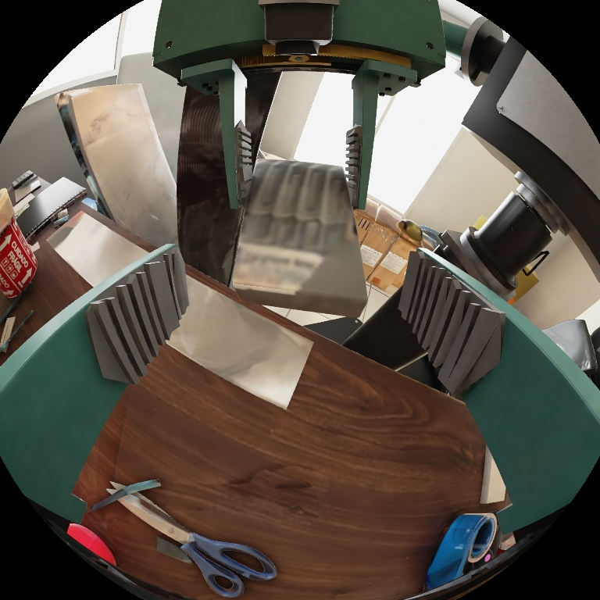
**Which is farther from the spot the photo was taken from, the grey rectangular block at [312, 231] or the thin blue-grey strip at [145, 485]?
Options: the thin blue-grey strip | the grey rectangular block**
the thin blue-grey strip

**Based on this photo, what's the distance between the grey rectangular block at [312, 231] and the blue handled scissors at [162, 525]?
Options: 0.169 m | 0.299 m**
0.299 m

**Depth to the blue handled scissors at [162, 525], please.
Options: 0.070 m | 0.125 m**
0.125 m

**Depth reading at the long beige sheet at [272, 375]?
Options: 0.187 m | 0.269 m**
0.269 m

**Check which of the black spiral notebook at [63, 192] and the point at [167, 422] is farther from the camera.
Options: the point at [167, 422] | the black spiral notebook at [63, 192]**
the black spiral notebook at [63, 192]

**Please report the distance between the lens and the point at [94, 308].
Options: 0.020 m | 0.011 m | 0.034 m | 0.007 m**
0.034 m

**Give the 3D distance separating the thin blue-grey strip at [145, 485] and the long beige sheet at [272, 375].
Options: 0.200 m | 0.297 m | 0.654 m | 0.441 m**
0.200 m

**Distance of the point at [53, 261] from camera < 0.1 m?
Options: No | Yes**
No

